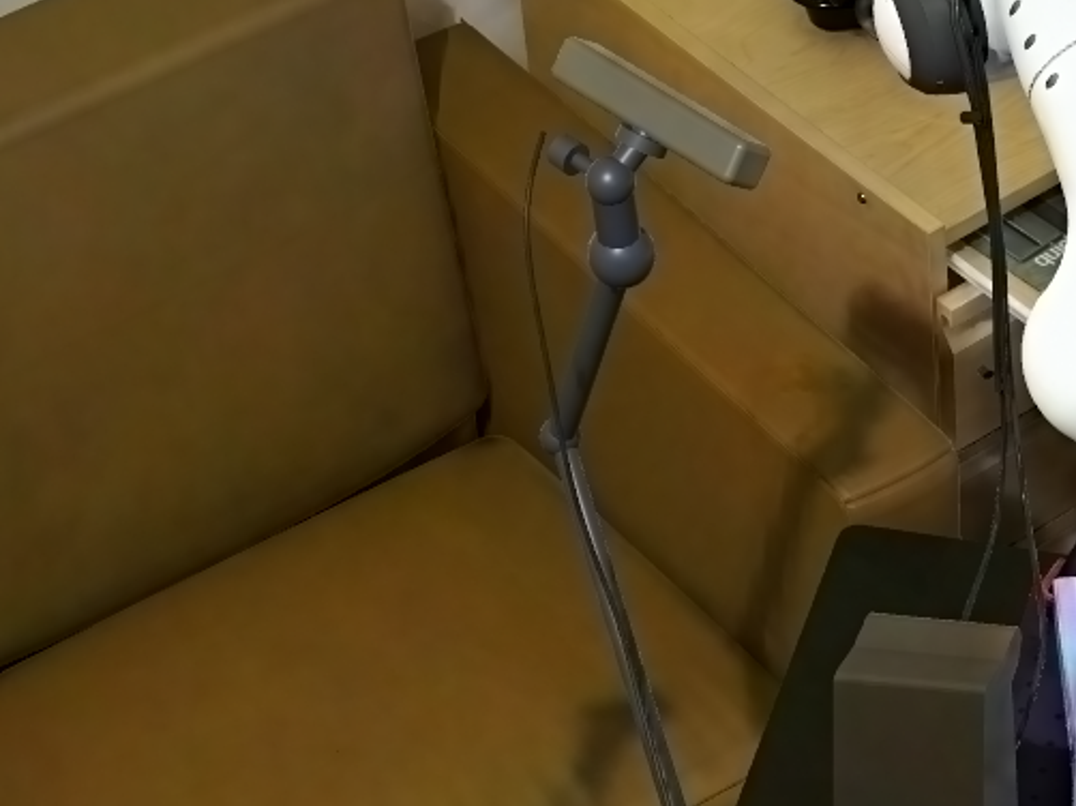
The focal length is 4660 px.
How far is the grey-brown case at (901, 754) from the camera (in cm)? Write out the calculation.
Physical size ≈ 11.4 cm
Opposite edges: (833, 753), (1015, 757)
Size in the image = sqrt((1015 - 833)^2 + (757 - 753)^2) = 182 px
Distance from the camera = focal length * physical size / size in the image = 4660 * 11.4 / 182 = 291.9 cm
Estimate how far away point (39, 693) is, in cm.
366.6
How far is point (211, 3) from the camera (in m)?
3.64
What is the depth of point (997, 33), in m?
3.01
